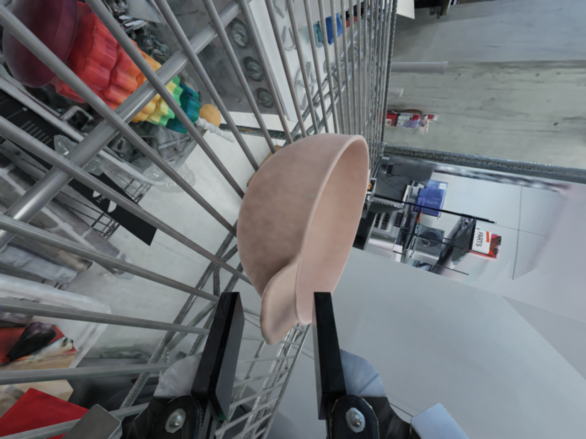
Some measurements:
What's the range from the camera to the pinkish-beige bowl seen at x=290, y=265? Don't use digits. Four inches.
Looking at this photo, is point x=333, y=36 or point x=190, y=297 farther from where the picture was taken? Point x=333, y=36.
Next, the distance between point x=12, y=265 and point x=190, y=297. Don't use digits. Twenty-one inches.
